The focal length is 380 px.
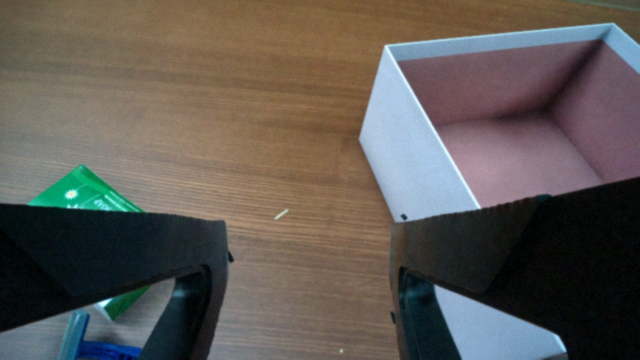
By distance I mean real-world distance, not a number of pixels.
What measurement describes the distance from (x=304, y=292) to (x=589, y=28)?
0.28m

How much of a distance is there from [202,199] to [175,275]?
0.22 m

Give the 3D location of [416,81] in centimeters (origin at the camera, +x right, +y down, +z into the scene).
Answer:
(7.0, -7.2, 27.6)

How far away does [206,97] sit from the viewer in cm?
32.7

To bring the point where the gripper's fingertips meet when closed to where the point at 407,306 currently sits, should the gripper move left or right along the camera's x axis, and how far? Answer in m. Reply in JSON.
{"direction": "right", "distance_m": 0.020}

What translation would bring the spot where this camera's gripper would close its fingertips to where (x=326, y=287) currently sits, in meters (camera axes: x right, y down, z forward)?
(0.008, 0.052, 0.157)

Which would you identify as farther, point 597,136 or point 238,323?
point 597,136

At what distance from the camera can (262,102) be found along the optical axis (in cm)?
33.0

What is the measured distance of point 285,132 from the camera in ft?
1.03

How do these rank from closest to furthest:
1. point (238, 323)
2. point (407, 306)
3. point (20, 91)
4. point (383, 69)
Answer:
point (407, 306)
point (238, 323)
point (383, 69)
point (20, 91)

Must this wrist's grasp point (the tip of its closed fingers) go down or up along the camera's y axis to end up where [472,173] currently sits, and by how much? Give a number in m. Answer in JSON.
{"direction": "up", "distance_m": 0.021}

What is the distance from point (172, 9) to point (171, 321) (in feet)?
1.32

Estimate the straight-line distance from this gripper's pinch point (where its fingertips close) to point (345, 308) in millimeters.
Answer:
164

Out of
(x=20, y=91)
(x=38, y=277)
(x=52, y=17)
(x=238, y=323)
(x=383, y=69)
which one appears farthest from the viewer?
(x=52, y=17)

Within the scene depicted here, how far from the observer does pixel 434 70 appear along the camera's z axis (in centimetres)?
27.2

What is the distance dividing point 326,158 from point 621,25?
433mm

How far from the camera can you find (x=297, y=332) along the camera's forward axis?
22.6cm

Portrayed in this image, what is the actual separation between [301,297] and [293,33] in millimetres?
271

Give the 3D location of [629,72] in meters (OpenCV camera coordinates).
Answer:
(0.228, -0.080, 0.280)

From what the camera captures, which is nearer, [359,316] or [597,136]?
[359,316]

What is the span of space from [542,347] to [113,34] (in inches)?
16.13

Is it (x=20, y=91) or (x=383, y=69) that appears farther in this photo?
(x=20, y=91)

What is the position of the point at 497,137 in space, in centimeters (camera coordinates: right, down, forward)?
(15.5, -3.7, 33.1)

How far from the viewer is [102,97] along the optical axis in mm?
315

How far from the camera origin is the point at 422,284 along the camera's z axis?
0.07 metres

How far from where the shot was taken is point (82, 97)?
31.4cm

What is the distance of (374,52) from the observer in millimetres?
385
